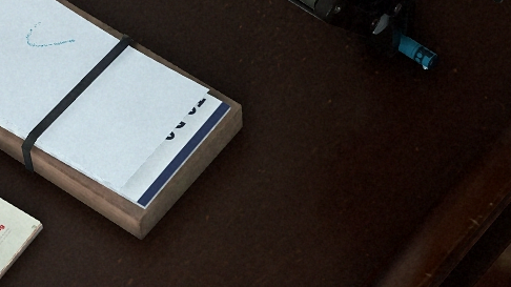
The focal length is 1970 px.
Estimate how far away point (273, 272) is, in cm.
91.7
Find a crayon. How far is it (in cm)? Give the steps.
Pixel: (411, 45)
Edges: (400, 42), (436, 65)
Size in pixels = sqrt((436 - 400)**2 + (65 - 42)**2) = 43 px
Actual size ~ 2.1 cm
Distance = focal length * actual size / size in pixels = 1970 * 2.1 / 43 = 96.2 cm
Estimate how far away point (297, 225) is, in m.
0.93
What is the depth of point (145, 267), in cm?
92.2
